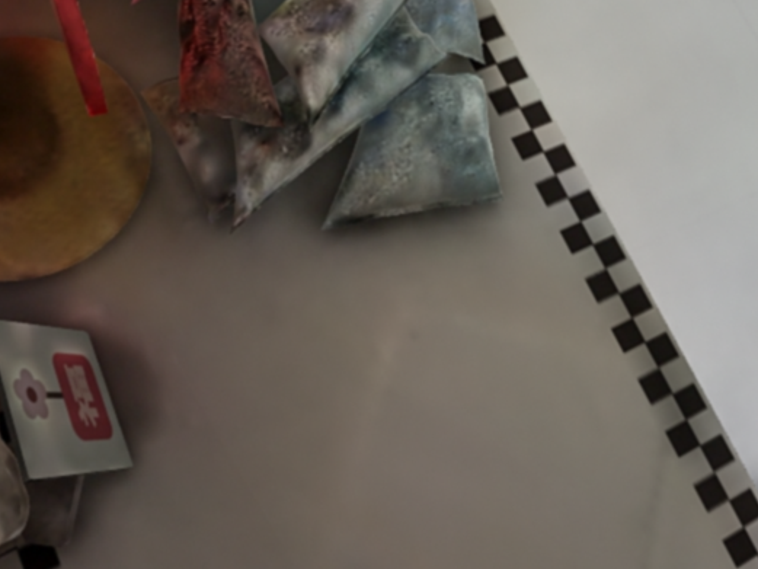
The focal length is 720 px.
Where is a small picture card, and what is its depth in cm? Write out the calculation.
Location: (48, 368)
Opposite edges: (36, 324), (78, 475)
Apparent size = sqrt((78 - 36)**2 + (475 - 324)**2) = 157 px
True size ~ 6.3 cm
Depth = focal length * true size / apparent size = 720 * 6.3 / 157 = 28.9 cm
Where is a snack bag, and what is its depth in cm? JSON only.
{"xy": [419, 136], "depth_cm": 33.9}
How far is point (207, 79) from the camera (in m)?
0.30
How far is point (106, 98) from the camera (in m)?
0.34
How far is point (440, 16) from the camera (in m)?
0.36
